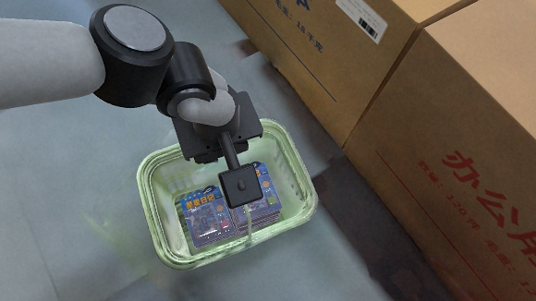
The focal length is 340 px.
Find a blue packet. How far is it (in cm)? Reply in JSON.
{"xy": [211, 203], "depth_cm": 79.0}
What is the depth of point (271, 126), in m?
0.721
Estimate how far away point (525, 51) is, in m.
0.483
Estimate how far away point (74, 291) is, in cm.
76.0
